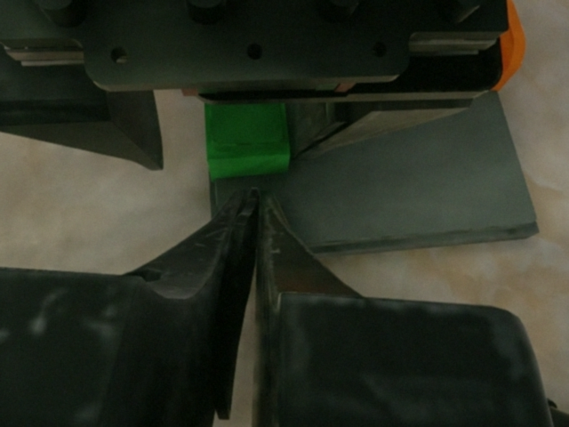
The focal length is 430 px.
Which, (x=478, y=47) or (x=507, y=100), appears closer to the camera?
(x=478, y=47)

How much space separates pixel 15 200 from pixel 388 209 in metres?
0.147

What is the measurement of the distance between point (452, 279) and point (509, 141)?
6.2 cm

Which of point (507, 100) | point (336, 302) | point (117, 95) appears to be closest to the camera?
point (336, 302)

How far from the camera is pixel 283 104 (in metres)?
0.161

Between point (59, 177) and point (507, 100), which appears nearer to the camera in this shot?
point (59, 177)

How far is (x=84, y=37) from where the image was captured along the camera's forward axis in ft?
0.206

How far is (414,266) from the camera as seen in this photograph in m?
0.174

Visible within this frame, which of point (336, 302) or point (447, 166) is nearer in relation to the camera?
point (336, 302)

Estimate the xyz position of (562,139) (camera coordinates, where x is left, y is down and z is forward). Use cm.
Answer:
(-12.7, -3.4, 19.8)

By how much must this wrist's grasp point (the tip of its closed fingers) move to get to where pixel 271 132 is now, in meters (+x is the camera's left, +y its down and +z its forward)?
(-0.004, -0.021, 0.010)

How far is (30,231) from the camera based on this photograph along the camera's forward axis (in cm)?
16.9

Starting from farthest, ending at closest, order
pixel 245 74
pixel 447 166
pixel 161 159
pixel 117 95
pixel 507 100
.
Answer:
1. pixel 507 100
2. pixel 447 166
3. pixel 161 159
4. pixel 117 95
5. pixel 245 74

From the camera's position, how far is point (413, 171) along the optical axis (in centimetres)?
17.1

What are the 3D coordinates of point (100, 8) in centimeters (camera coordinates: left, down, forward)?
(2.7, -3.0, 6.3)

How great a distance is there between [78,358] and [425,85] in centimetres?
7.4

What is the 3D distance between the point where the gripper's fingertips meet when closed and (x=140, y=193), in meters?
0.062

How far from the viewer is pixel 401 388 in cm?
3.3

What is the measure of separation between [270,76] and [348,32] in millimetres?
15

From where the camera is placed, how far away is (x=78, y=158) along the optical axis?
18.0cm

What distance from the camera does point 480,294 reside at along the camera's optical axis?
17.2 centimetres

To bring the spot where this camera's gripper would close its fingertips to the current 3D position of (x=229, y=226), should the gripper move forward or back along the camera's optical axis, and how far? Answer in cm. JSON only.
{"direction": "back", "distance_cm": 3.2}

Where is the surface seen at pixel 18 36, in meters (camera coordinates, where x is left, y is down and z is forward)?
(0.038, -0.025, 0.061)

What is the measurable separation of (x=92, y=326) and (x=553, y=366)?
182 mm

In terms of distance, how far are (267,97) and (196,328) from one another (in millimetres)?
43

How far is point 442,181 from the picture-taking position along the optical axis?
17.1 cm

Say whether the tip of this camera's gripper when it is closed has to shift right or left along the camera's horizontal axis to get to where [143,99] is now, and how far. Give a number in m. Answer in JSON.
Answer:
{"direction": "left", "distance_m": 0.032}
